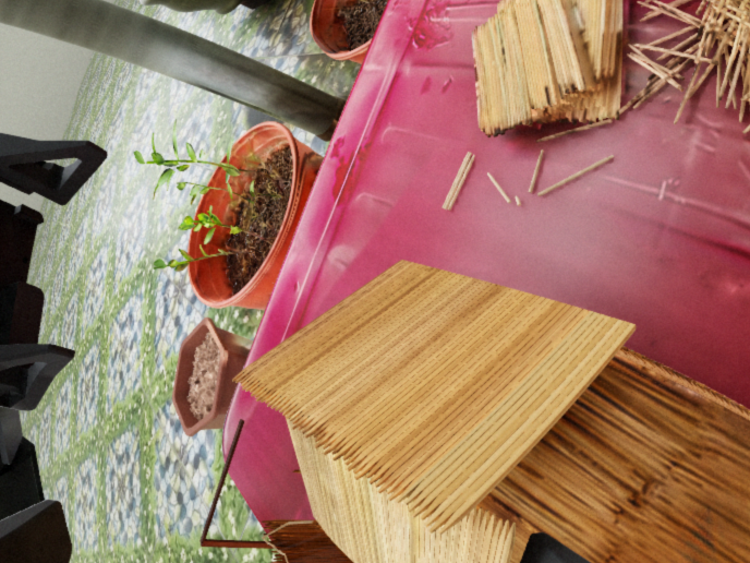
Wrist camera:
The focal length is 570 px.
Estimate the gripper-frame move that brings the fingertips to the light brown wooden panel at (414, 345). Roughly is fine. 3 centimetres to the right, 3 centimetres up, 4 centimetres forward
Estimate the gripper-frame move that brings the fingertips to pixel (544, 86). Roughly is fine. 9 centimetres to the right, 9 centimetres up, 14 centimetres forward
Looking at the image, does pixel (654, 501) sit to the right of the end effector? Yes
